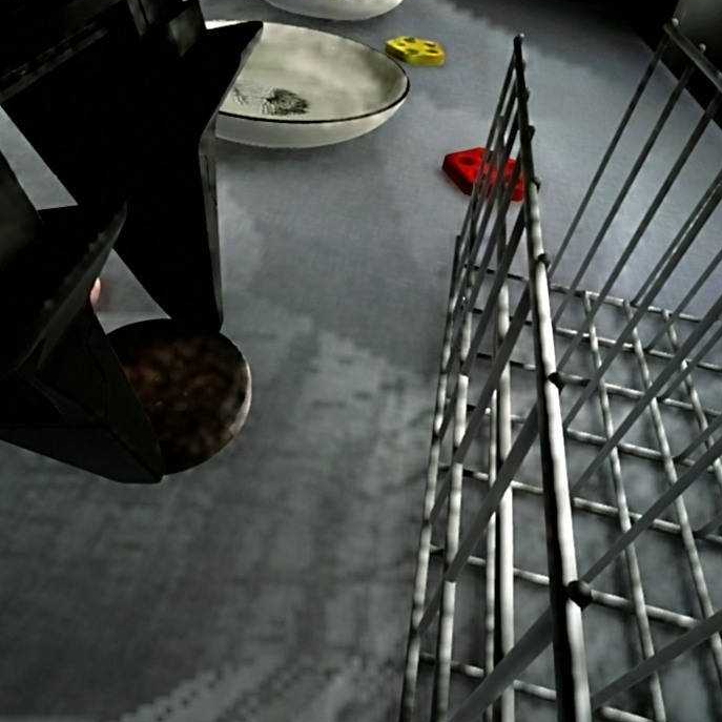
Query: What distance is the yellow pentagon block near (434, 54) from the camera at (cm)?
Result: 47.9 cm
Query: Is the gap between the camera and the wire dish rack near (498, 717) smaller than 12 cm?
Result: Yes
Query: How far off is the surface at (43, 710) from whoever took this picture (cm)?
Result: 12.4 cm
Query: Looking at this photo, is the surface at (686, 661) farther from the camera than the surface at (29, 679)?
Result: Yes
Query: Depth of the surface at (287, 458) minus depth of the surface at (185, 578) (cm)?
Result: 3.1 cm
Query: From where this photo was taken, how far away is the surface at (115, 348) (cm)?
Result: 14.1 cm
